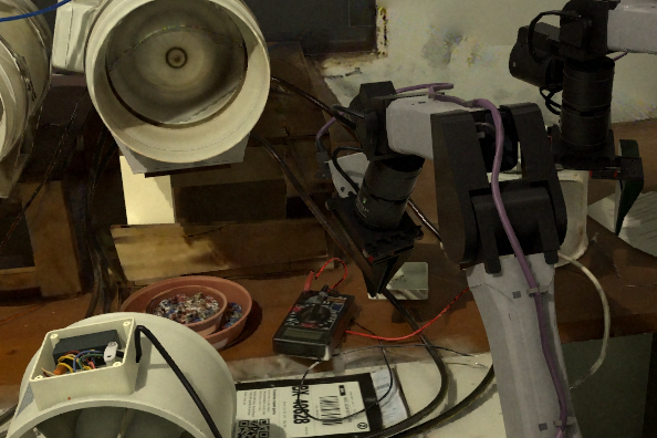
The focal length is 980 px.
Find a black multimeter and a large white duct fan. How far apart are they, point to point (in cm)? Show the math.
Black multimeter: at (329, 313), depth ≈ 122.7 cm
Large white duct fan: at (165, 106), depth ≈ 120.3 cm
Offset across the image ≈ 32.5 cm
Depth offset = 122.7 - 120.3 = 2.4 cm
Distance = √(offset across the image² + depth offset²) = √(32.5² + 2.4²) = 32.6 cm
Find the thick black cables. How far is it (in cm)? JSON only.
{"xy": [436, 421], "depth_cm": 109.9}
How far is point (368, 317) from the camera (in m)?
1.268
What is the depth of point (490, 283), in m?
0.781
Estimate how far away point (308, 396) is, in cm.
115.6
